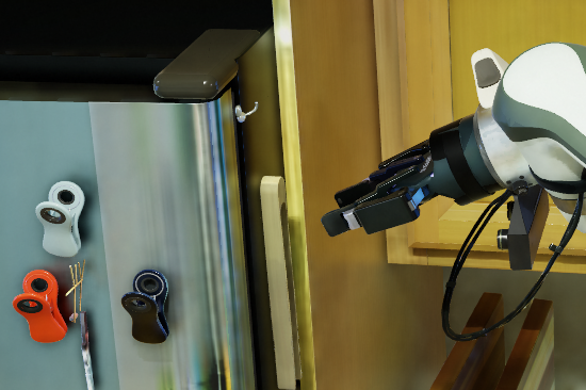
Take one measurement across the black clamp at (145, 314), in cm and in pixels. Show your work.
True span: about 6.8 cm
Opposite edges: (144, 269), (146, 343)
Apparent span = sqrt((146 - 144)^2 + (343 - 269)^2) = 74 px
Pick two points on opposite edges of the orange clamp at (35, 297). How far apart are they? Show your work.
True span: about 6.9 cm
Opposite edges: (30, 271), (45, 342)
Apparent span = sqrt((45 - 30)^2 + (342 - 271)^2) = 73 px
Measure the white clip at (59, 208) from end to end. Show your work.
True span: about 6.9 cm
Opposite edges: (56, 255), (62, 181)
Apparent span = sqrt((62 - 56)^2 + (255 - 181)^2) = 74 px
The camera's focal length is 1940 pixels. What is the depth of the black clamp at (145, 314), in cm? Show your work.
Depth = focal length * true span / apparent span = 1940 * 6.8 / 74 = 178.3 cm
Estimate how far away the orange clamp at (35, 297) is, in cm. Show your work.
Depth = focal length * true span / apparent span = 1940 * 6.9 / 73 = 183.4 cm
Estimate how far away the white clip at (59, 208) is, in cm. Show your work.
Depth = focal length * true span / apparent span = 1940 * 6.9 / 74 = 180.9 cm
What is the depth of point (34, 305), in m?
1.814
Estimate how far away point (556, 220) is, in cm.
216.0
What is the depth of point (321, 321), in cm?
200.0
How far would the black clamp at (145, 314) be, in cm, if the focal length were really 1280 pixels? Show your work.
Depth = focal length * true span / apparent span = 1280 * 6.8 / 74 = 117.6 cm
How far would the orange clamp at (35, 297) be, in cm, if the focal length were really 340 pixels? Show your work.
Depth = focal length * true span / apparent span = 340 * 6.9 / 73 = 32.1 cm
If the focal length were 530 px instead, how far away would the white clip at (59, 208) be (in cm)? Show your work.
Depth = focal length * true span / apparent span = 530 * 6.9 / 74 = 49.4 cm
